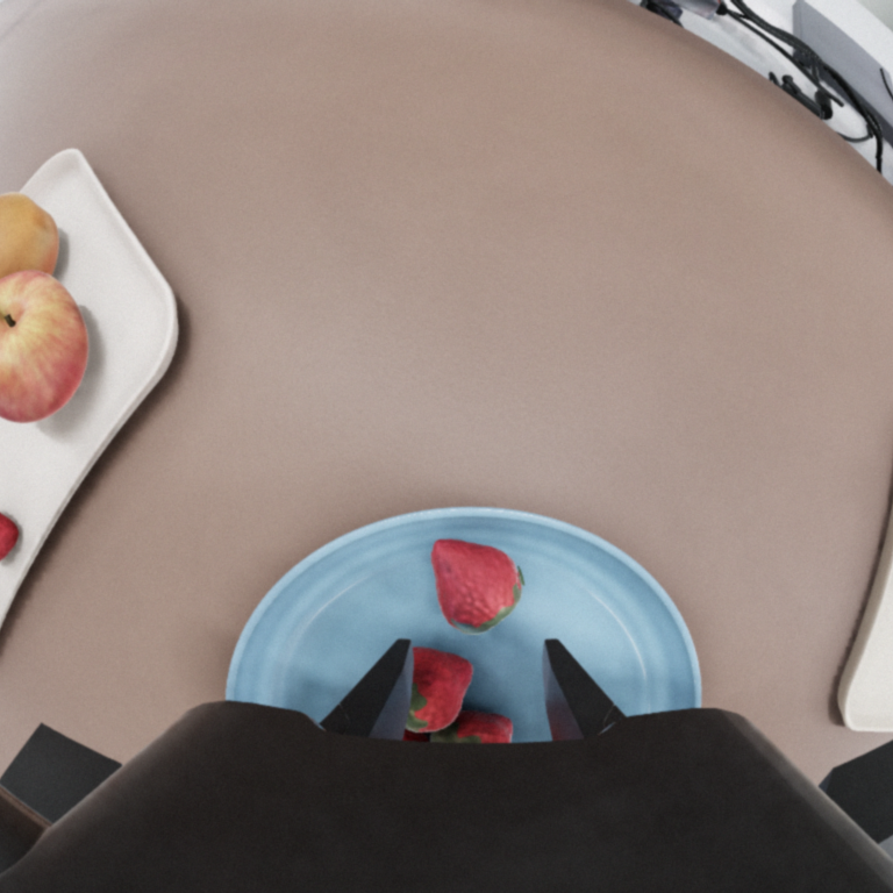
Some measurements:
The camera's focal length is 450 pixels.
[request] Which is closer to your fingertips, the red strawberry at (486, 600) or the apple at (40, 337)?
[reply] the red strawberry
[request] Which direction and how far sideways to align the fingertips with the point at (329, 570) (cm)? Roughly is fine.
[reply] 6 centimeters left
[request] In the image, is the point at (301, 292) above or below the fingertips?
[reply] above
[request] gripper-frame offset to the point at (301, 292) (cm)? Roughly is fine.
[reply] 8 centimeters left, 11 centimeters up, 10 centimeters forward
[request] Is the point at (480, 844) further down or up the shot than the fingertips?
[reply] down
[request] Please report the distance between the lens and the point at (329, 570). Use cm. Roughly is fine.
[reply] about 16 centimeters
